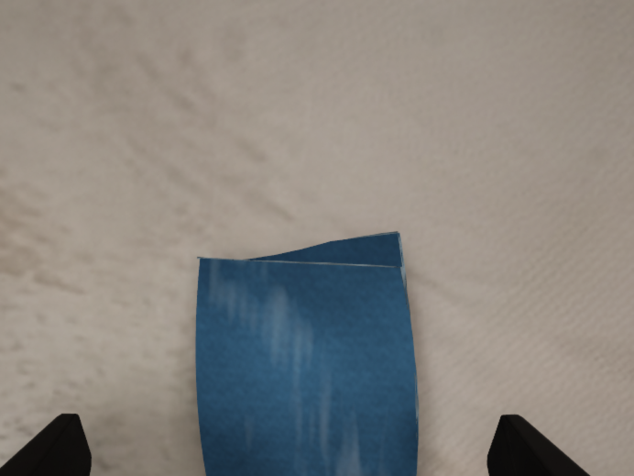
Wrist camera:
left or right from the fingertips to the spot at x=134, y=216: left
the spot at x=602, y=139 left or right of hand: right
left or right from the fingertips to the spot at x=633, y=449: right
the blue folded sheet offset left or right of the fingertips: right by 0.4 centimeters
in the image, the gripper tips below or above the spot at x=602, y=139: below
